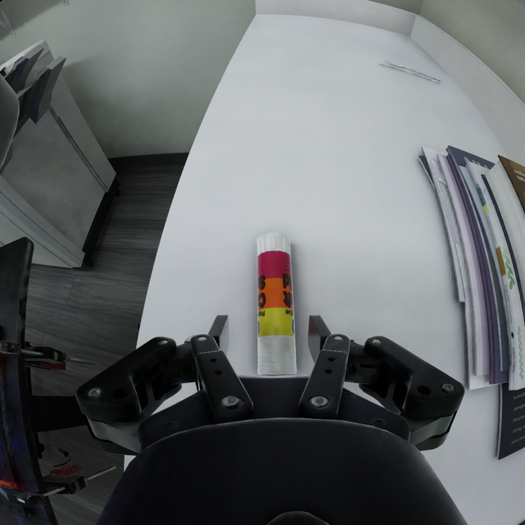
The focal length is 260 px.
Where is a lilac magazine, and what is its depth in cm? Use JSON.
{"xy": [478, 311], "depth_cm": 19.3}
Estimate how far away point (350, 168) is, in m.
0.293
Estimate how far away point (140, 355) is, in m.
0.101
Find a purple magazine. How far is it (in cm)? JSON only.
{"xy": [497, 376], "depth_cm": 15.8}
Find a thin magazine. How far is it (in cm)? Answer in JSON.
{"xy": [484, 224], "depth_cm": 21.4}
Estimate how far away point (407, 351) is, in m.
0.101
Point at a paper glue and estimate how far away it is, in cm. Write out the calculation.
Position in the image: (278, 313)
Opposite edges: (257, 285), (292, 284)
Size in the image = √((292 − 257)² + (285 − 284)²) = 35 px
Physical size ≈ 2.8 cm
Depth = focal length × physical size / size in the image = 260 × 2.8 / 35 = 20.8 cm
